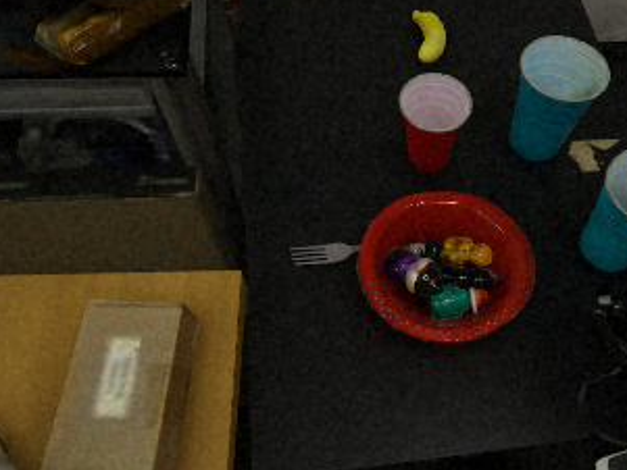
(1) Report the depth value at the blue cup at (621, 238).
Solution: I'd estimate 50.6 cm.
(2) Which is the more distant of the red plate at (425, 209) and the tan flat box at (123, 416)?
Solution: The more distant is the red plate.
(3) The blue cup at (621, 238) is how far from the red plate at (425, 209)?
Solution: I get 20.2 cm.
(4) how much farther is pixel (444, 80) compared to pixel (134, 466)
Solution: 17.0 cm farther.
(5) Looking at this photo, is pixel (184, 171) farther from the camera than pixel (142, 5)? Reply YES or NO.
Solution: YES
